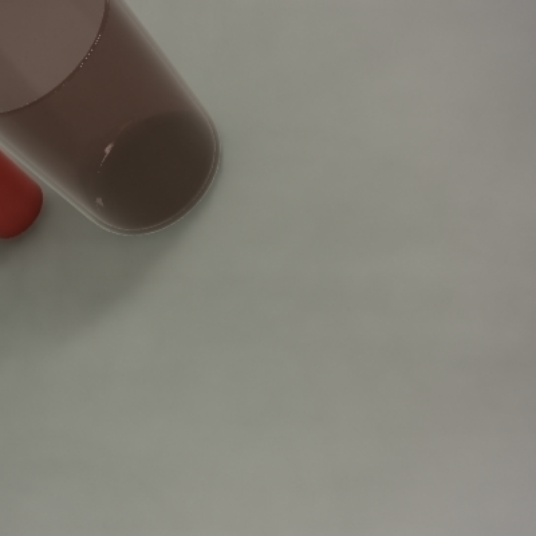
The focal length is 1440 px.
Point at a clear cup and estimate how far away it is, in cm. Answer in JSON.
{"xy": [149, 136], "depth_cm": 49.3}
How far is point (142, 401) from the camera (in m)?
0.502
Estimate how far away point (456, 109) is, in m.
0.496
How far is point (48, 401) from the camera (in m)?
0.522
